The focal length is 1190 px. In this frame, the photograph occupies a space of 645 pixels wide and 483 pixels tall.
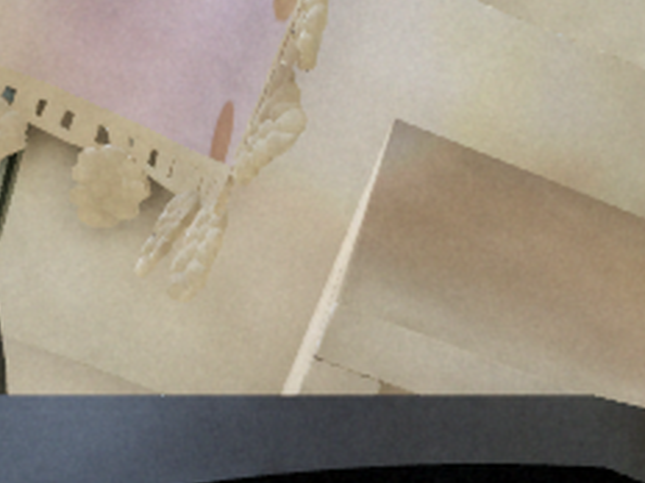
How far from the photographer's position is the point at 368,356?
25.6 centimetres

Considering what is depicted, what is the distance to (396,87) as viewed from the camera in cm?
33.5

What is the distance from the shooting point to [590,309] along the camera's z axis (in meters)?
0.283

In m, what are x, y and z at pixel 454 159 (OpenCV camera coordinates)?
(0.037, -0.023, 0.329)

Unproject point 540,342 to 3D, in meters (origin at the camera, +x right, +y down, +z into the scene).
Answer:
(0.049, 0.023, 0.263)

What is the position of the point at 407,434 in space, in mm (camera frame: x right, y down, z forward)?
(1, 3, 18)

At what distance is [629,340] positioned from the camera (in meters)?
0.277

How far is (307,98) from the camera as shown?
342 mm

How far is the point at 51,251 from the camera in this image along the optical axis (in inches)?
15.00

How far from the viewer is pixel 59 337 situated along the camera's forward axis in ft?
1.297

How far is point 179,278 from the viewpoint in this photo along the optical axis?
30.7cm

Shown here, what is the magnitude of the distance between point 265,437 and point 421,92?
320 mm

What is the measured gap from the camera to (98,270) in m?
0.381
